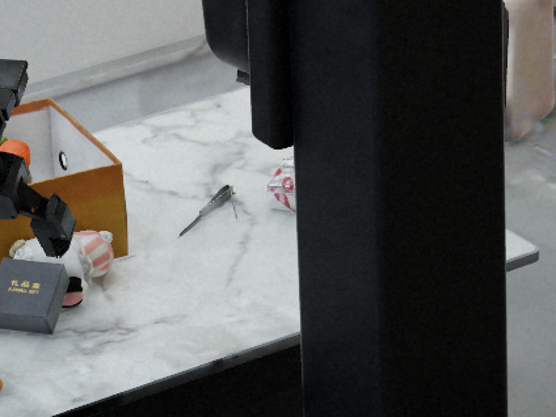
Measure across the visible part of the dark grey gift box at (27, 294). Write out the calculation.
True size ≈ 8.0 cm
Opposite edges: (23, 331), (31, 260)
Apparent size = √((31 - 23)² + (331 - 260)²) = 71 px
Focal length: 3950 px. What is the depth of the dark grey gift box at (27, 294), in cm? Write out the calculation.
Depth = focal length · true size / apparent size = 3950 · 8.0 / 71 = 445.1 cm
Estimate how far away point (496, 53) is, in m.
3.759
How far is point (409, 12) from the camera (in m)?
3.689
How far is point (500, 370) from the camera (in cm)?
389.9
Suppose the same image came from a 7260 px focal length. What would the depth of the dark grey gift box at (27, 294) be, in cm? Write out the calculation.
Depth = focal length · true size / apparent size = 7260 · 8.0 / 71 = 818.0 cm
